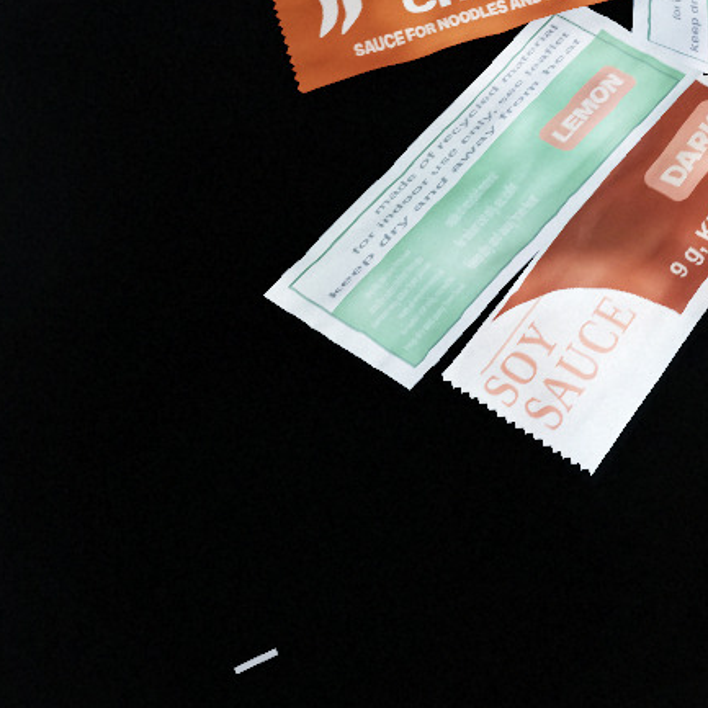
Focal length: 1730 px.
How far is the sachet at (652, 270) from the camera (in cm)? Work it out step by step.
Real span ≈ 3.5 cm
Endpoints: (572, 214), (706, 307)
Span in the image = √((706 − 572)² + (307 − 214)²) = 163 px
Depth = focal length × real span / span in the image = 1730 × 3.5 / 163 = 37.1 cm
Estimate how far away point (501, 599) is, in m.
0.323
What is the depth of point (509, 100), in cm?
36.9
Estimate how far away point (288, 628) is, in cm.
32.2
